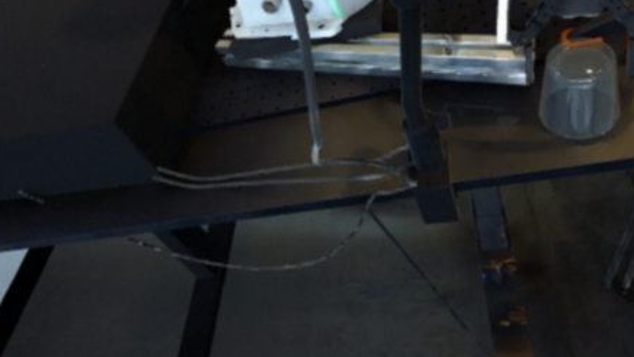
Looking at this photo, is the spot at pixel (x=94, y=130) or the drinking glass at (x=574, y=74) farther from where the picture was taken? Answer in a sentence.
Between the drinking glass at (x=574, y=74) and the spot at pixel (x=94, y=130), the one that lies farther from the camera is the spot at pixel (x=94, y=130).
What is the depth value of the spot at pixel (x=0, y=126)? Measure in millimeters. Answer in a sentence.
Relative to the camera, the spot at pixel (x=0, y=126) sits at a depth of 681 mm.
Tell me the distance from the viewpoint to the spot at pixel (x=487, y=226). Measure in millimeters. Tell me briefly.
The depth of the spot at pixel (x=487, y=226) is 1101 mm.
